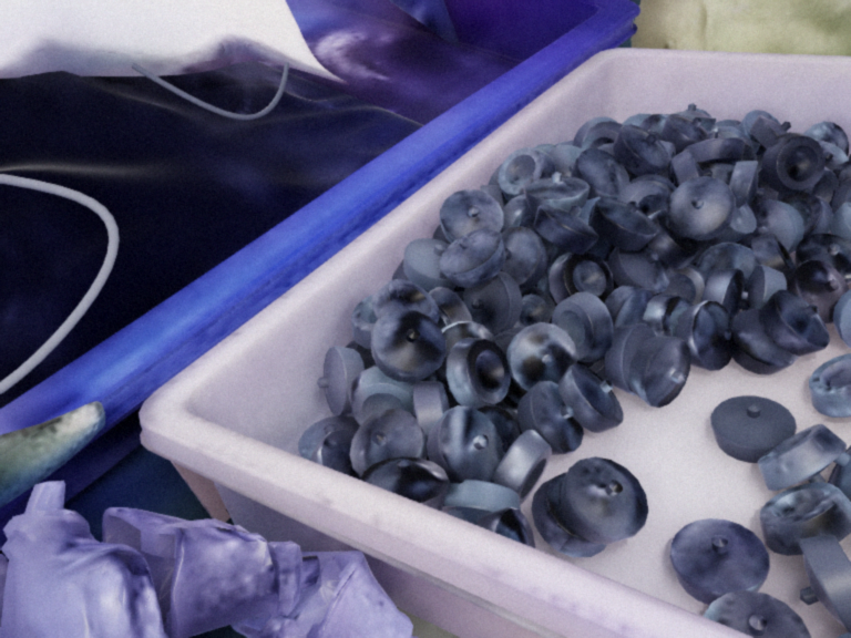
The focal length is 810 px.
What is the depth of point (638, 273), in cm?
34.1
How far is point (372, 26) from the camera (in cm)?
66.6
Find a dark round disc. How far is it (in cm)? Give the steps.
Pixel: (701, 573)
Edges: (673, 569), (764, 546)
Apparent span = sqrt((764 - 673)**2 + (569 - 546)**2) = 94 px
Actual span ~ 2.9 cm
Depth = focal length * actual span / apparent span = 810 * 2.9 / 94 = 25.0 cm
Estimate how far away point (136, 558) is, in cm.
21.5
